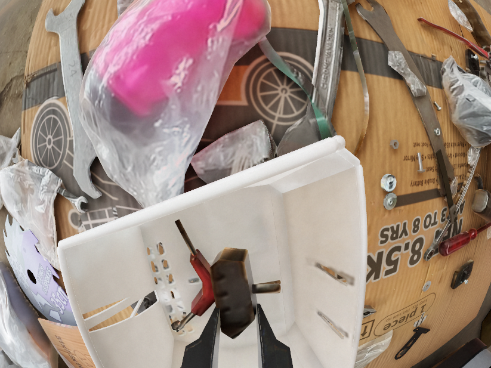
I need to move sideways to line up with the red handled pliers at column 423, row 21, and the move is 24.0 cm to the right.
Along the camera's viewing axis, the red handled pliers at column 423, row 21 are 16.7 cm out.
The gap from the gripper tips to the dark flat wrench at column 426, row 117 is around 27.0 cm.
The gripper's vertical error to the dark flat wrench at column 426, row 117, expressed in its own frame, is 10.9 cm up.
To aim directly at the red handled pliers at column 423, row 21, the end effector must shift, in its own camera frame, up.
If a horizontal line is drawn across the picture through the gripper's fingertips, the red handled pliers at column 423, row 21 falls above it.
